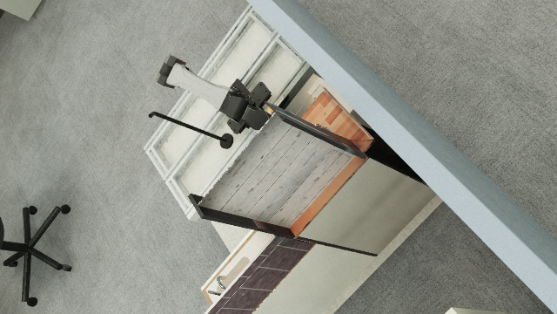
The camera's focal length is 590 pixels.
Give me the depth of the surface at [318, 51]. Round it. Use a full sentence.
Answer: As far as I can tell, the surface at [318, 51] is 1.6 m from the camera.
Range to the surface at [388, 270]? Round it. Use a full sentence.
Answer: The surface at [388, 270] appears at a camera distance of 2.2 m.
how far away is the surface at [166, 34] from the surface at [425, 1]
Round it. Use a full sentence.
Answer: Measured point to point, the surface at [425, 1] and the surface at [166, 34] are 1.6 m apart.
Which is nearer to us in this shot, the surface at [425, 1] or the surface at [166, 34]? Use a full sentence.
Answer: For the surface at [425, 1] versus the surface at [166, 34], closer to the camera is the surface at [425, 1].
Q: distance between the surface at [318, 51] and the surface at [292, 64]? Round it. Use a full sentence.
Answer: In the real scene, the surface at [318, 51] and the surface at [292, 64] are separated by 0.5 m, point to point.
